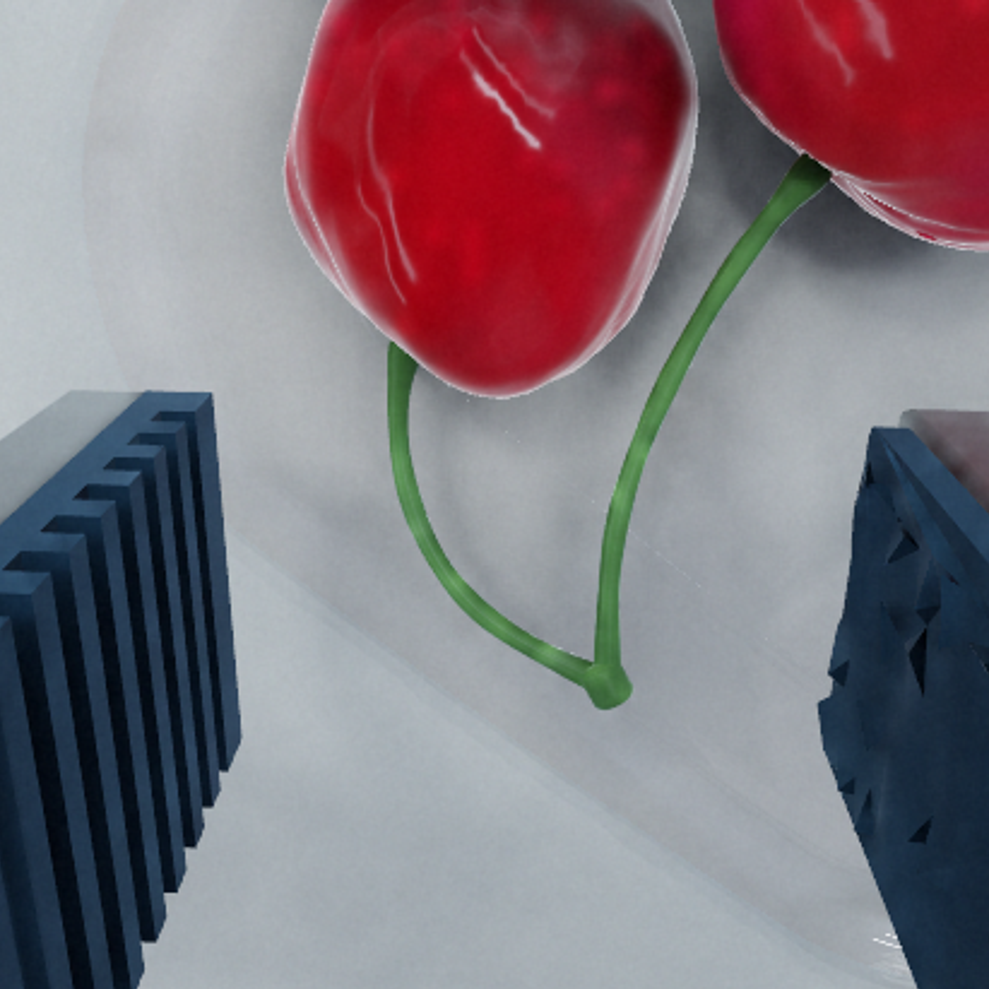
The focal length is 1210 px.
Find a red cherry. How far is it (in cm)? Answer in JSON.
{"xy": [451, 160], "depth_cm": 7.8}
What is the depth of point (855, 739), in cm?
7.0
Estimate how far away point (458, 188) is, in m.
0.078
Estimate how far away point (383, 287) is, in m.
0.083
